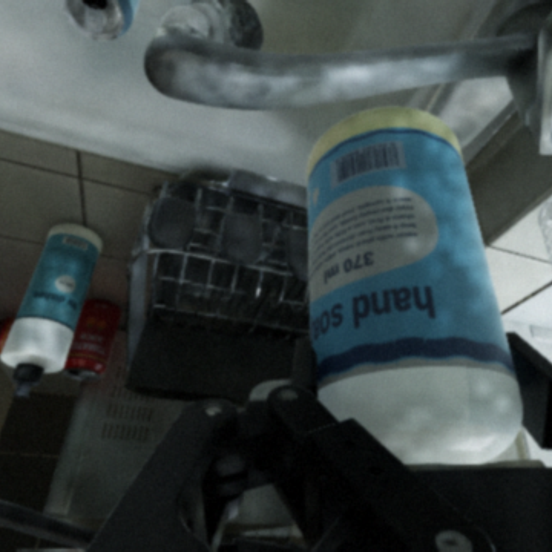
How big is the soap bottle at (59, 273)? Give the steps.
Physical size ~ 17.6 cm
Endpoints: (31, 363), (75, 224)
Size in the image = sqrt((75 - 31)**2 + (363 - 224)**2) = 146 px
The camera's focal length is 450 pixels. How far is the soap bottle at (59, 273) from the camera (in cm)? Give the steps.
Depth = focal length * physical size / size in the image = 450 * 17.6 / 146 = 54.2 cm
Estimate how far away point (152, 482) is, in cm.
8.3
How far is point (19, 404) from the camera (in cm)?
114.6
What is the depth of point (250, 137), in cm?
50.7
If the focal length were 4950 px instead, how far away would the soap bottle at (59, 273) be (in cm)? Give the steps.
Depth = focal length * physical size / size in the image = 4950 * 17.6 / 146 = 596.7 cm
